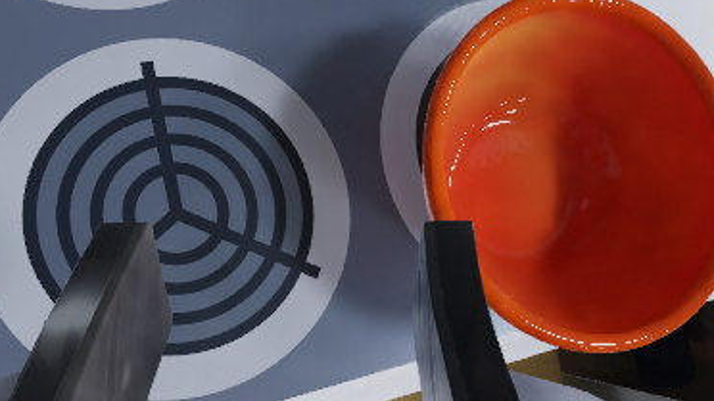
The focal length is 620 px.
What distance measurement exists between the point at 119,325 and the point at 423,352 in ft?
0.128

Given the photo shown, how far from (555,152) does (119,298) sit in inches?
7.82

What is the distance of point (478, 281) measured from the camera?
0.076m

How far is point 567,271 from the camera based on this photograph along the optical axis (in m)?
0.227

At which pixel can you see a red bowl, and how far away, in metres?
[534,91], 0.232 metres

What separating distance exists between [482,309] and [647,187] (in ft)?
0.592

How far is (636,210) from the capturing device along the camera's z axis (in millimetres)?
229

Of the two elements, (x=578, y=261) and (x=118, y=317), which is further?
(x=578, y=261)

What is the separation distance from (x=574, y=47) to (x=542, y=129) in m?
0.035

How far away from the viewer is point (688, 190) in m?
0.215

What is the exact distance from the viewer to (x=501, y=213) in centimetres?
23.0

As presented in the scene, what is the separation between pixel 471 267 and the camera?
0.256 feet

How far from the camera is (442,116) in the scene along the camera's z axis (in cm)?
17.4

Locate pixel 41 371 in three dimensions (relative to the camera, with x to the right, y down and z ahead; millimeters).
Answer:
(-32, 18, 63)

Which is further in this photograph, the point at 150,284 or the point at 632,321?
the point at 632,321

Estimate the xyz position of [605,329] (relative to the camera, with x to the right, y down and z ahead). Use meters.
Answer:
(0.075, 0.039, 0.188)

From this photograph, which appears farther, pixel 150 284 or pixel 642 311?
pixel 642 311

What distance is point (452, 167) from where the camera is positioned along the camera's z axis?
0.226 m
